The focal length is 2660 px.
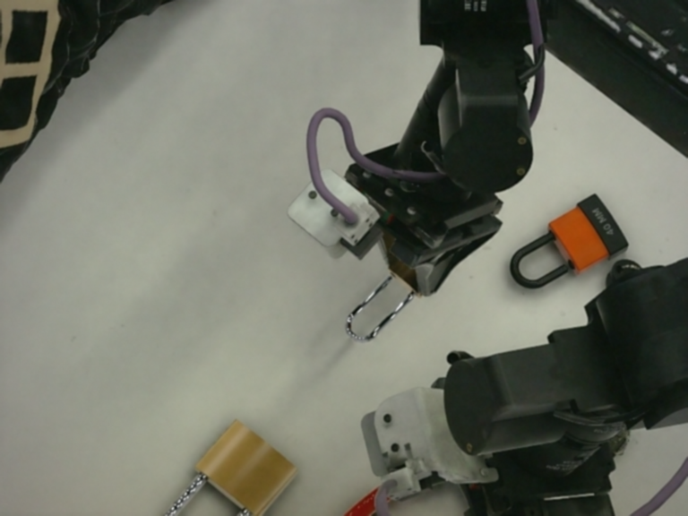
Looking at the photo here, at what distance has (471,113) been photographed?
5.334ft

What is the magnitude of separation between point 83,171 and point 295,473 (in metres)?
0.278

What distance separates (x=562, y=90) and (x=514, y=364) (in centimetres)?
47.2

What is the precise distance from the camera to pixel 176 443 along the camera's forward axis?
1.875 metres

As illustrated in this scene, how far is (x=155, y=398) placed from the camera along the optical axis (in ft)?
6.188

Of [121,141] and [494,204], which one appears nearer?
[494,204]

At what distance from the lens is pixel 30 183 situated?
1.939 metres

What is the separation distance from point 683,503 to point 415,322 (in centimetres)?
22.9

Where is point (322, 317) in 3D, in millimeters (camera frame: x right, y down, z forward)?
(-15, 43, 1906)

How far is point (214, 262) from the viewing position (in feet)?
6.296

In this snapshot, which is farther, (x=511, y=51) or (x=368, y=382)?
(x=368, y=382)

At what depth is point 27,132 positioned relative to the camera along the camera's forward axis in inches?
72.54

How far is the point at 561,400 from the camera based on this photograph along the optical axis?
1534 mm

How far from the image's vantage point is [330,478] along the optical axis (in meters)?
1.867

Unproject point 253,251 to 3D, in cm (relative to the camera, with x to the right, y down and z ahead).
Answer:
(-6.5, -0.5, 192.2)

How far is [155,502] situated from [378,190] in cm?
29.3

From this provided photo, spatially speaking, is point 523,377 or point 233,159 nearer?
point 523,377
